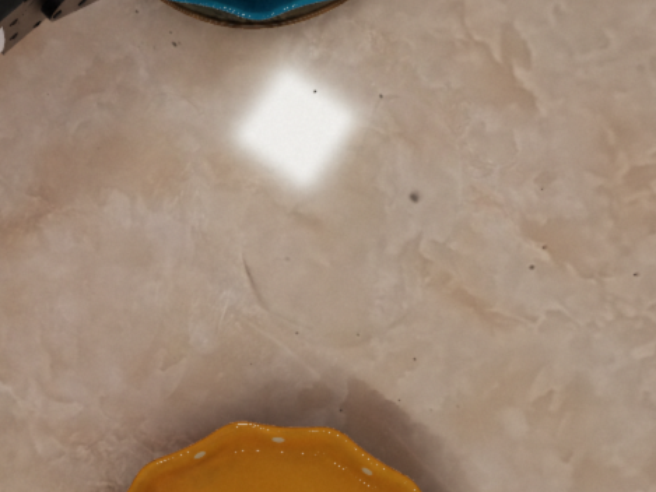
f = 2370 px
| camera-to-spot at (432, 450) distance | 1.3 meters. |
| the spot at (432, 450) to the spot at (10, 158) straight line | 0.3 meters. |
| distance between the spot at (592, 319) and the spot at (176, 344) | 0.2 meters. |
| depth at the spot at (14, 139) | 1.3 meters. |
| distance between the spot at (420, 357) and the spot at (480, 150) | 0.1 meters. |
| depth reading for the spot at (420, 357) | 1.3 meters. |
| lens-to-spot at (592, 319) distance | 1.3 meters. |
